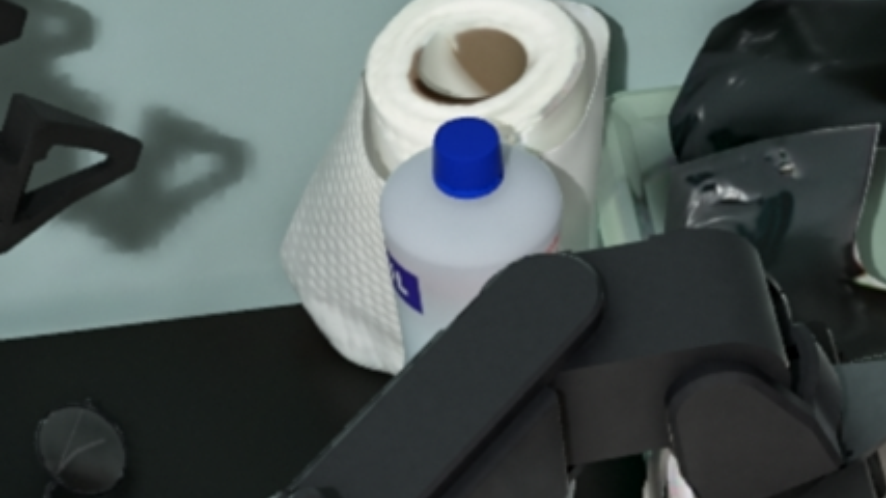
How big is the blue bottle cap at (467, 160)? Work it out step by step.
Physical span ≈ 3.5 cm
Edge pixels: (467, 116), (467, 190)
Apparent span = 190 - 116 = 74 px
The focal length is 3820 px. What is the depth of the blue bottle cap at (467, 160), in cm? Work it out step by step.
Distance = focal length * physical span / apparent span = 3820 * 3.5 / 74 = 180.7 cm
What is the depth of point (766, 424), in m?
1.44
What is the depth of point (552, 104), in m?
1.81
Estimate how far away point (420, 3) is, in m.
1.85
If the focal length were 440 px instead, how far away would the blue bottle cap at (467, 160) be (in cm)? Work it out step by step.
Distance = focal length * physical span / apparent span = 440 * 3.5 / 74 = 20.8 cm
